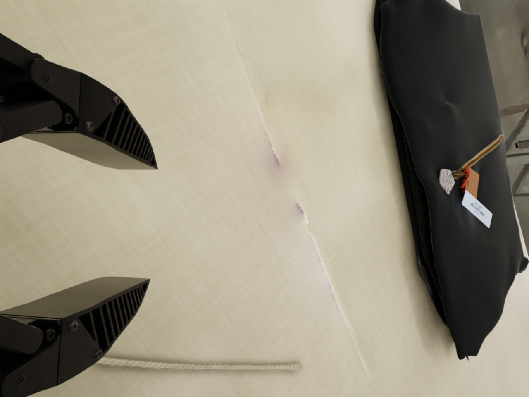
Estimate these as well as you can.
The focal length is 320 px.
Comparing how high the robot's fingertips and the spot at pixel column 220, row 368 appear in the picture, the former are higher.
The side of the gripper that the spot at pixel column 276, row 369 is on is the right.
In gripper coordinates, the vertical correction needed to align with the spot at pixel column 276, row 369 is 17.2 centimetres down.
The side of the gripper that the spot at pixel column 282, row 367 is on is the right.
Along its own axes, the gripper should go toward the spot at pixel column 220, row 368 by 0.3 centimetres right and 15.0 centimetres down.
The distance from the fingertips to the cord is 19.8 centimetres.
